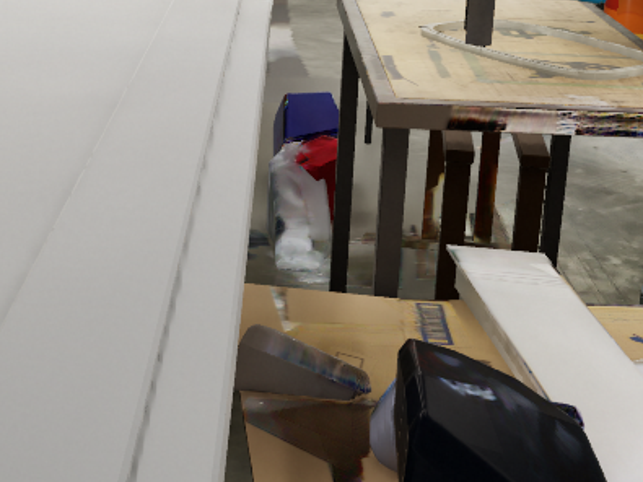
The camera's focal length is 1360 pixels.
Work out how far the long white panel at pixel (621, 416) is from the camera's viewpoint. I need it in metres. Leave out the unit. 1.31
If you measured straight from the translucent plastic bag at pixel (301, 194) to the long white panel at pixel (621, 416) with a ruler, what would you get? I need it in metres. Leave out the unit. 2.17
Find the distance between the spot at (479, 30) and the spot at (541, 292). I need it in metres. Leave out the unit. 0.31
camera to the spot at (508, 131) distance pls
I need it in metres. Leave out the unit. 1.61
